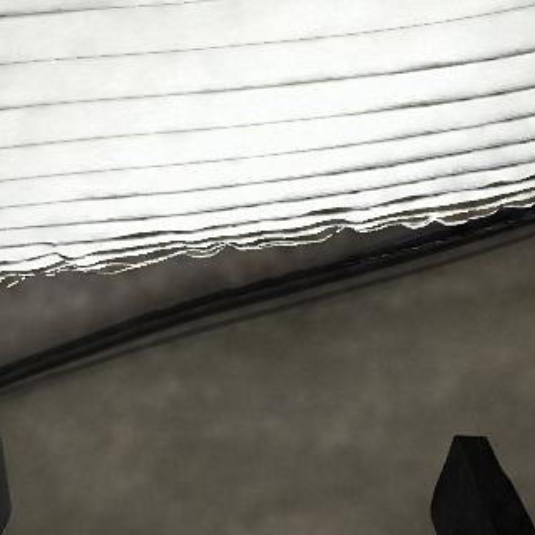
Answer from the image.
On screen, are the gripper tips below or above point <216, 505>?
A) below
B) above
B)

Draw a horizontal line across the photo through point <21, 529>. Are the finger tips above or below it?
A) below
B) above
B)

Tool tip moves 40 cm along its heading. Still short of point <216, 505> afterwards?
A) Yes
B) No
B)

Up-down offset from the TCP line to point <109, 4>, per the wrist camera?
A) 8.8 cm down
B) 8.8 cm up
B)

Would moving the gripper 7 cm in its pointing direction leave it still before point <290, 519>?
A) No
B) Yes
B)

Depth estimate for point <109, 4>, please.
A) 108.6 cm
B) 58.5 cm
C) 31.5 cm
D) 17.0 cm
D)

